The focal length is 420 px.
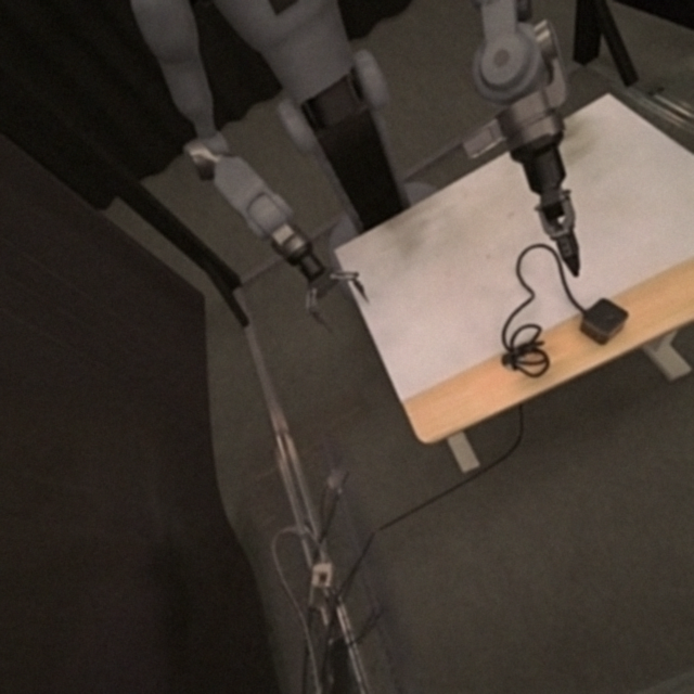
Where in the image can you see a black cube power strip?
(594,319)

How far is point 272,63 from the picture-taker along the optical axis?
0.92m

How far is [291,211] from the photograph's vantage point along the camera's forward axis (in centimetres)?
93.2

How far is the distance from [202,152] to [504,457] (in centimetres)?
127.3

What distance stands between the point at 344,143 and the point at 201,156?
373 mm

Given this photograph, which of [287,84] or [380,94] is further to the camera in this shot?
[380,94]

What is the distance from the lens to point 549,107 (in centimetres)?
55.1

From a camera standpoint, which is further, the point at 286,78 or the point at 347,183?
the point at 347,183

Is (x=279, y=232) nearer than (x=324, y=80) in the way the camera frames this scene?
Yes

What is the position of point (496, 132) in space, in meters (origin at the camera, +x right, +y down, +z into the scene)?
(0.210, -0.302, 0.592)

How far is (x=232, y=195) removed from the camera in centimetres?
97.0

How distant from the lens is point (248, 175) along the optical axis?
0.97 meters

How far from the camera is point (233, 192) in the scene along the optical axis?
97.2cm

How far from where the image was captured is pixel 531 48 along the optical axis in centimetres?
52.7

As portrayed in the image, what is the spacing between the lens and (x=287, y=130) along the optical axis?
3.470ft

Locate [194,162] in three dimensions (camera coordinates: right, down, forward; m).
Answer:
(-0.389, -0.472, 1.072)

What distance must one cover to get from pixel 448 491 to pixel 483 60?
124.4 centimetres

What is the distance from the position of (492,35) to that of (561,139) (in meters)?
0.16
